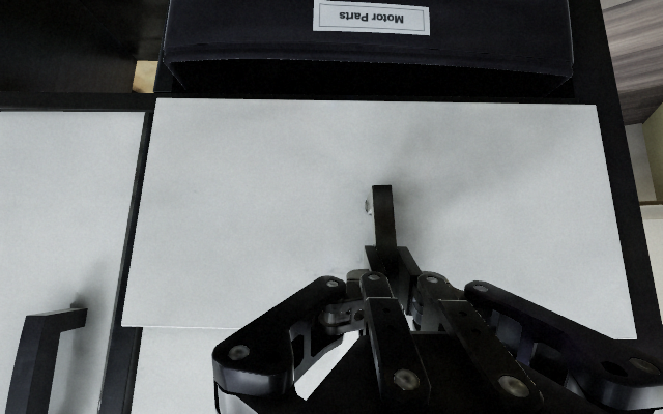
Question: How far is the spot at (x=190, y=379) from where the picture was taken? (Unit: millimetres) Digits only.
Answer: 196

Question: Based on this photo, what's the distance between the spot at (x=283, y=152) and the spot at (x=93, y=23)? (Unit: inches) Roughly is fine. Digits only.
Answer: 26

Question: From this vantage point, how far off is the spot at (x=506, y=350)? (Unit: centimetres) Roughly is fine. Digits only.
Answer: 8

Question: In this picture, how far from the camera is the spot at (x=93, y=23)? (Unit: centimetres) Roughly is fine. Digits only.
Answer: 56

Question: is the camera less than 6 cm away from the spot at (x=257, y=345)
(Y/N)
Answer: N

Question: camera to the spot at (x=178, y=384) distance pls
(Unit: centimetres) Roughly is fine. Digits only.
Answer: 20

